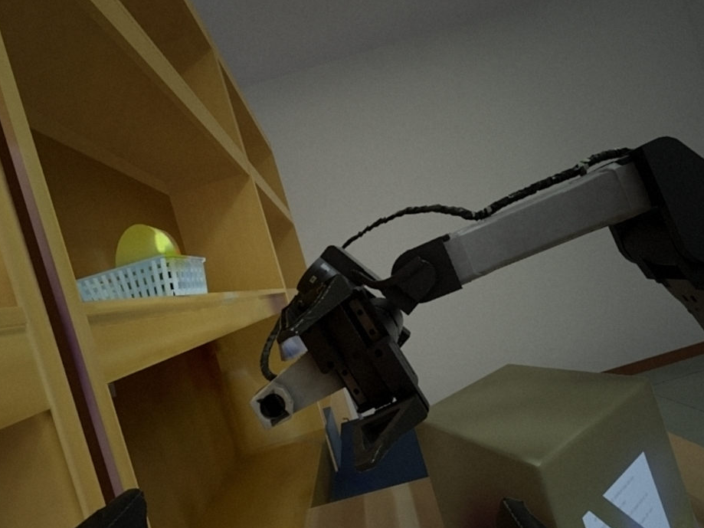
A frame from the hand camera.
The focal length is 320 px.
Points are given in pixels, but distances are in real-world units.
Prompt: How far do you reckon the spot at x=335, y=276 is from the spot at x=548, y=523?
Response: 25.9 cm

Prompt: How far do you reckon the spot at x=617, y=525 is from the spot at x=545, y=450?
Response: 9.9 cm

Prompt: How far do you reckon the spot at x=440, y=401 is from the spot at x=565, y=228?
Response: 25.1 cm

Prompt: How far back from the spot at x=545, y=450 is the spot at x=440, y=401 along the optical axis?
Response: 15.6 cm

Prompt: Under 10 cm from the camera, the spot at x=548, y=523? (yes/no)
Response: no

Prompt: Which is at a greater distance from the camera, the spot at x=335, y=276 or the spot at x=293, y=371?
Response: the spot at x=293, y=371

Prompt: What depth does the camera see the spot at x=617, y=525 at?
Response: 26.3 cm

